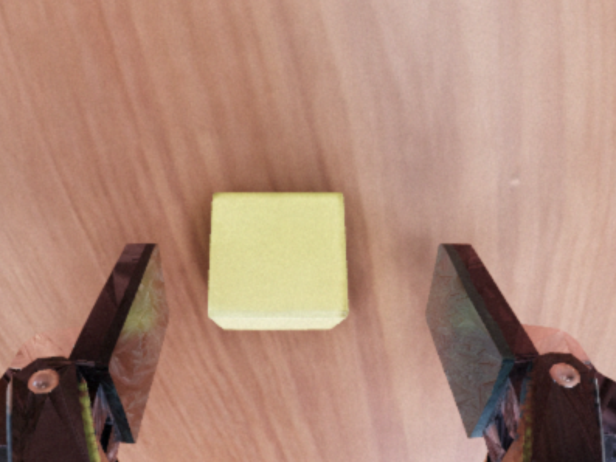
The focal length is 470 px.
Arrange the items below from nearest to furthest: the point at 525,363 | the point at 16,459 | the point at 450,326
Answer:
the point at 16,459 < the point at 525,363 < the point at 450,326

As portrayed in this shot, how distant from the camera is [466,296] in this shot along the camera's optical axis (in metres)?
0.08

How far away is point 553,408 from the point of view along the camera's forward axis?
54 millimetres

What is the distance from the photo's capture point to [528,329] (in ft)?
0.25

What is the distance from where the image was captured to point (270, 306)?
0.314ft

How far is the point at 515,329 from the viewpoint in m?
0.07

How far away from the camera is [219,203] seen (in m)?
0.10

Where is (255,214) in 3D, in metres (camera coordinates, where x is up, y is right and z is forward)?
(0.004, -0.011, 0.101)

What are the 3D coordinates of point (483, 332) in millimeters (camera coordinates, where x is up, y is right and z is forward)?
(-17, 30, 75)

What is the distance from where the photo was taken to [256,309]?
0.10 metres

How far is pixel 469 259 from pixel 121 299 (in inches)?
2.67

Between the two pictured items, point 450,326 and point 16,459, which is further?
point 450,326

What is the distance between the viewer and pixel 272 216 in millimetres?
102

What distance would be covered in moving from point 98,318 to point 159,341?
2.4 cm

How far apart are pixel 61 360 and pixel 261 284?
4.6cm

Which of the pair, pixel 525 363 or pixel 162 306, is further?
pixel 162 306

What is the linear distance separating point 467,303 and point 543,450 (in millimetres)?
36

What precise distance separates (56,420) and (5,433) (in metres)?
0.01

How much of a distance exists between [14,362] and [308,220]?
0.07 meters

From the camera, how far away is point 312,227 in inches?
4.00

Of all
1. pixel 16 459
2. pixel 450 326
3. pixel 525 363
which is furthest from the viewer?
pixel 450 326

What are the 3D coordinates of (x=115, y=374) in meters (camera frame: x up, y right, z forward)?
(-0.023, -0.030, 0.066)
